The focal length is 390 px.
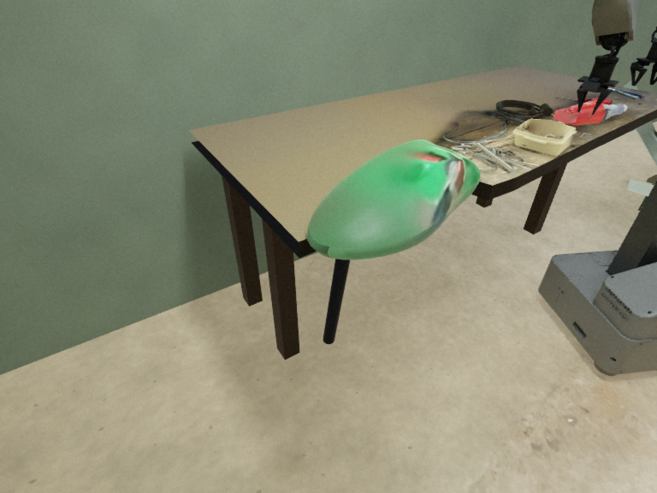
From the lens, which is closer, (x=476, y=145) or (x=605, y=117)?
(x=476, y=145)

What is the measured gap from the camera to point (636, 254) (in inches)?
59.98

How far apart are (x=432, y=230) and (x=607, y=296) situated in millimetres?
1024

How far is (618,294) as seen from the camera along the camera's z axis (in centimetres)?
140.5

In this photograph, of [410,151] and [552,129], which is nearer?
[410,151]

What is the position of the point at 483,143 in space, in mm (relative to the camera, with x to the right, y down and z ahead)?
(488, -324, 1235)

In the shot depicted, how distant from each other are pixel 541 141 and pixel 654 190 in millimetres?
600

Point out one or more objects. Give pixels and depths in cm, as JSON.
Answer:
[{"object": "green ovoid", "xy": [390, 219], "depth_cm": 80.7}, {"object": "beige plastic bin", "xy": [553, 146], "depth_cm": 119.2}]

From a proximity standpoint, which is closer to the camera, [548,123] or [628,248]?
[548,123]

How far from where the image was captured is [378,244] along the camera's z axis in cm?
78.2

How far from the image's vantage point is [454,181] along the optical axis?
0.938 m

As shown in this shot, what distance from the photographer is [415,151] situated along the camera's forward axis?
3.334ft

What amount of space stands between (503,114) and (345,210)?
3.342 feet

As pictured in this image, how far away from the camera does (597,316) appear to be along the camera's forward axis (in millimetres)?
1492

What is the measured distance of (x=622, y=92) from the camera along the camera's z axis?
5.604 ft

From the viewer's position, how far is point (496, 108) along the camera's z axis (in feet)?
5.048

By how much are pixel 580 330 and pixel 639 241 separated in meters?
0.409

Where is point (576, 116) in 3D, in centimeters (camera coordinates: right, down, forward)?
(87.6, -45.9, 139.0)
